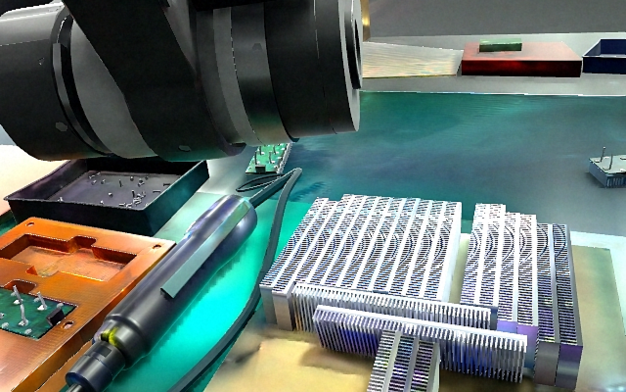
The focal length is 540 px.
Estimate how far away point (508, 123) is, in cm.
86.2
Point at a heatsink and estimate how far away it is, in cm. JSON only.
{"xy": [377, 381], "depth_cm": 37.3}
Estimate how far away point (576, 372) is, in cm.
39.4
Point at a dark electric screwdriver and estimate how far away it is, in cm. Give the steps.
Pixel: (149, 304)
Opposite edges: (140, 280), (179, 316)
Size in pixels = √((179 − 140)² + (316 − 280)²) = 53 px
True size ≈ 4.9 cm
Depth = focal length × true size / size in pixels = 540 × 4.9 / 53 = 49.9 cm
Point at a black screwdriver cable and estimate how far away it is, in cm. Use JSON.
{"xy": [271, 190], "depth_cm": 66.9}
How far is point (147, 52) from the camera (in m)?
0.199
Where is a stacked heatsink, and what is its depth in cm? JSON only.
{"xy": [290, 272], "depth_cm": 49.6}
